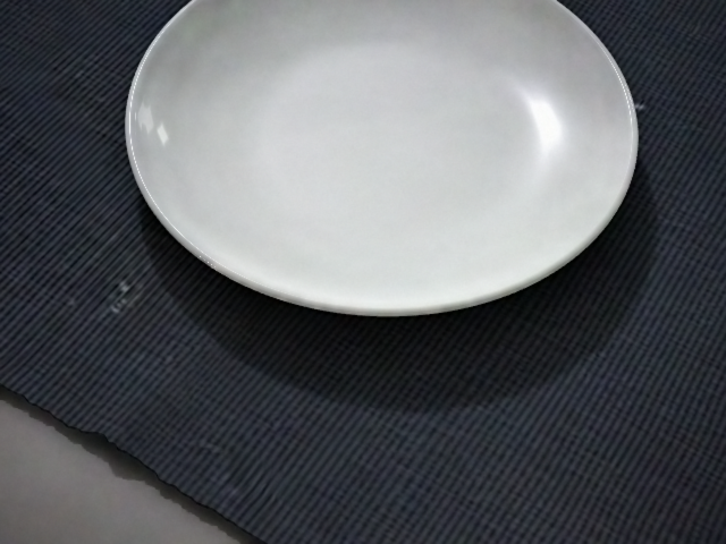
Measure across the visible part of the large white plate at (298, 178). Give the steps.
Actual span ≈ 19.0 cm
Edges: (128, 158), (636, 158)
Span in the image = 636 - 128 = 508 px
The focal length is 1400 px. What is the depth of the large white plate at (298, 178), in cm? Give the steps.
Distance = focal length · actual span / span in the image = 1400 · 19.0 / 508 = 52.4 cm
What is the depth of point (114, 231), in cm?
52.2
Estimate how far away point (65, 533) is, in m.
0.448
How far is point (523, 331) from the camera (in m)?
0.501
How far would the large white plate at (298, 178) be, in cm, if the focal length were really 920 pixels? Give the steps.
Distance = focal length · actual span / span in the image = 920 · 19.0 / 508 = 34.4 cm
